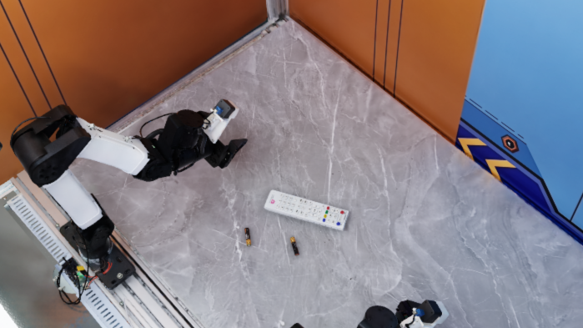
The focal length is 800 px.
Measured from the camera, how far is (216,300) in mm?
1675

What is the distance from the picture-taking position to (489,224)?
1750 mm

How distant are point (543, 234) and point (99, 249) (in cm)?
95.0

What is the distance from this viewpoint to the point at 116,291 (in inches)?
66.93

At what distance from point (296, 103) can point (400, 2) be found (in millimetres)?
375

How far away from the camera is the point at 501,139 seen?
5.744 feet

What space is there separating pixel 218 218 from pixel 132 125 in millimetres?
356

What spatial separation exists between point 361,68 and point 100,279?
2.755 ft

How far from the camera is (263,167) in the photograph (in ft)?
6.111

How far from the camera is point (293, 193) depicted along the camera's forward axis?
181.8 centimetres

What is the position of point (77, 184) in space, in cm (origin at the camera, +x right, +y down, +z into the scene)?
(-40.3, 3.8, 151.3)

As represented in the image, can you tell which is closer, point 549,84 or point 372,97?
point 549,84

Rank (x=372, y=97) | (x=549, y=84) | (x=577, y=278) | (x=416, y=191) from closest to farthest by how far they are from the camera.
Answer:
(x=549, y=84), (x=577, y=278), (x=416, y=191), (x=372, y=97)

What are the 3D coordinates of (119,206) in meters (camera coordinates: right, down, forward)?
(-0.391, 0.097, 1.823)

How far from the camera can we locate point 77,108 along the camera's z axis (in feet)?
6.202

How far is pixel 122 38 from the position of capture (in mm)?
1846

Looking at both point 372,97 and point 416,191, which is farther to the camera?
point 372,97
